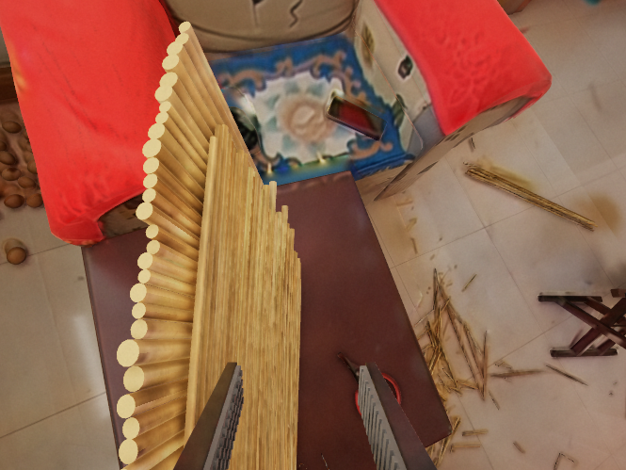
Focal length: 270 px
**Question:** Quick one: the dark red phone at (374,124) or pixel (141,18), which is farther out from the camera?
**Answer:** the dark red phone at (374,124)

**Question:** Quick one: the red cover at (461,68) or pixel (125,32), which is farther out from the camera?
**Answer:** the red cover at (461,68)

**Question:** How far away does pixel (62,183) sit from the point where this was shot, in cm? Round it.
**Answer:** around 41 centimetres

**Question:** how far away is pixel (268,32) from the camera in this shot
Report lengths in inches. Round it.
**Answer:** around 31 inches

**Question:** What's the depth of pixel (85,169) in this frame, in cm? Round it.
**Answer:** around 41 centimetres

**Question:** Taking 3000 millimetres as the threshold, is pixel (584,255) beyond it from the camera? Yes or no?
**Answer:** no

